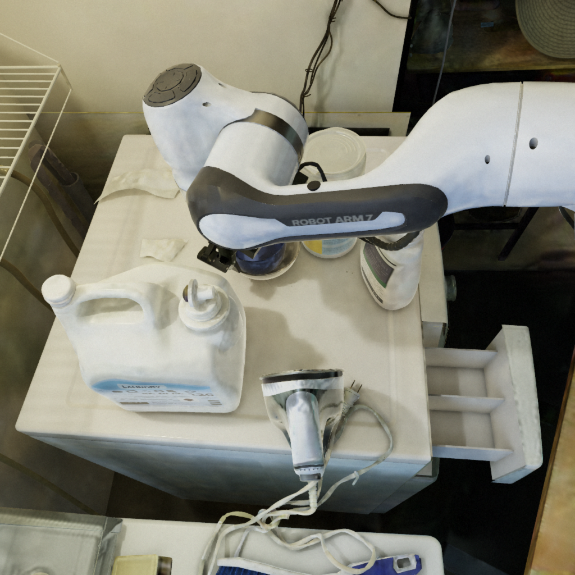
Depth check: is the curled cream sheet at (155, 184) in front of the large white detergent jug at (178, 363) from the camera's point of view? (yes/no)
No.
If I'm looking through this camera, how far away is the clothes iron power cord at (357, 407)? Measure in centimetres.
70.1
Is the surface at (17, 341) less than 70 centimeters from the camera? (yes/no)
No.
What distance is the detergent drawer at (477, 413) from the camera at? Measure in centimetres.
81.1
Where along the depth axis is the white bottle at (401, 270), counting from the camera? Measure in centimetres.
68.7
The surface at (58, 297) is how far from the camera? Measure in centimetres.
53.8
